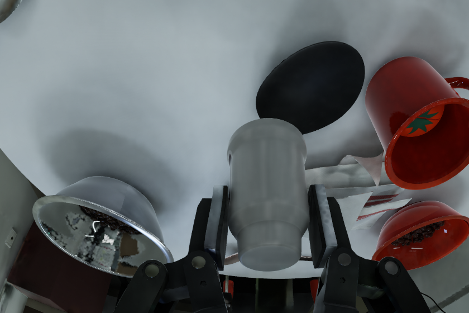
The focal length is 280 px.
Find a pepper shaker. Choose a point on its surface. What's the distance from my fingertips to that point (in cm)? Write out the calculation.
Where the fingertips would meet: at (267, 192), depth ≈ 14.2 cm
Pepper shaker: at (264, 179), depth ≈ 12.1 cm
Ahead = object depth - fingertip depth = 12.1 - 14.2 = -2.1 cm
Right of the fingertips ≈ -0.3 cm
Down from the fingertips ≈ -0.9 cm
Straight-line distance = √(ahead² + right² + down²) = √((-2.1)² + (-0.3)² + (-0.9)²) = 2.3 cm
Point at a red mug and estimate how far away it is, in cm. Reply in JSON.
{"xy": [407, 97], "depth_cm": 18.3}
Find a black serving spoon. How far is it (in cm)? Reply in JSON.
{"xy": [338, 73], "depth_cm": 21.1}
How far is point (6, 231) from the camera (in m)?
1.14
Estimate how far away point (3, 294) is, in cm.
102.8
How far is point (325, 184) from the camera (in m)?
0.31
